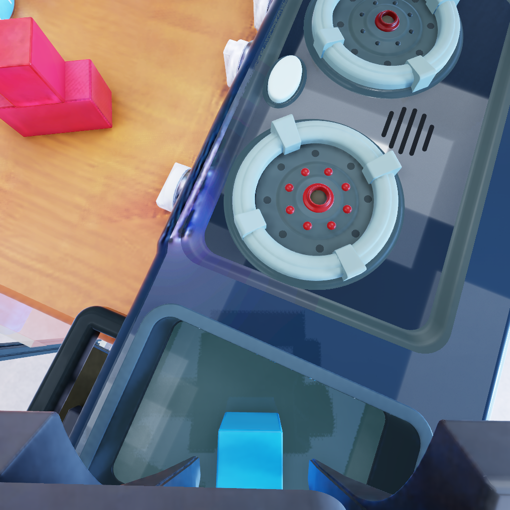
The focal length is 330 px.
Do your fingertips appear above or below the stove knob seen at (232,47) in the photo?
Below.
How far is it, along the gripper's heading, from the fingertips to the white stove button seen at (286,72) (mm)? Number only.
95
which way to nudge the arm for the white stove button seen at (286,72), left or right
right
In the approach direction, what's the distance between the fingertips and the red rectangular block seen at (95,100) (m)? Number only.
0.111
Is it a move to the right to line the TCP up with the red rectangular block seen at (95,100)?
No.
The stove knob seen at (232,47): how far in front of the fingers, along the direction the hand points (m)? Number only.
0.120
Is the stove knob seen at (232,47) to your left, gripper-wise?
Yes.
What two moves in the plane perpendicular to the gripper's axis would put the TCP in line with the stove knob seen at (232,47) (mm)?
16 to the left; 189 up
